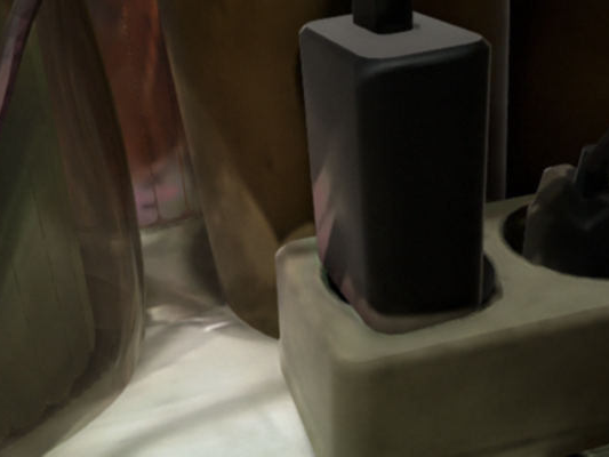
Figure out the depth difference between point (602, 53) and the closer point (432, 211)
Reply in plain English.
by 55 mm
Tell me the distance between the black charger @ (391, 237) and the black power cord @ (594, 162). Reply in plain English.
I'd say 59 mm.
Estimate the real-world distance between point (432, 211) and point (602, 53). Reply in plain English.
It comes to 88 mm.
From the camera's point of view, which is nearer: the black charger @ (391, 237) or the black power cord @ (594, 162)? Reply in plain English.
The black charger, it seems.
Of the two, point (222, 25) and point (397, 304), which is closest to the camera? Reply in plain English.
Point (397, 304) is closest.
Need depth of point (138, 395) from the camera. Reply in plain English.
It's 191 mm away.
